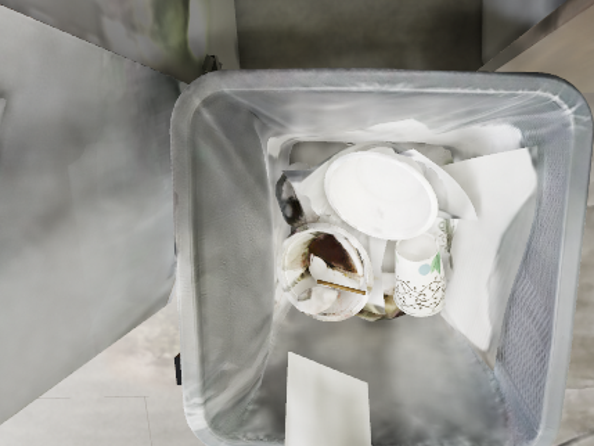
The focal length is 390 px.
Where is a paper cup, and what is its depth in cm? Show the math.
Location: (423, 292)
Opposite edges: (396, 274), (444, 274)
Size in the image = 444 - 396 = 48 px
Actual size ≈ 7.0 cm
Depth = focal length * actual size / size in the image = 390 * 7.0 / 48 = 56.9 cm
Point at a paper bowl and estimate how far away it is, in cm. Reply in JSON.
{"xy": [399, 207], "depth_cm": 57.0}
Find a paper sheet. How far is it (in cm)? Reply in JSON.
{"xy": [510, 191], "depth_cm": 43.9}
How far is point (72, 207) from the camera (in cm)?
44.7
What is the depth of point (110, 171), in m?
0.487
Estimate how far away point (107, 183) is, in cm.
49.1
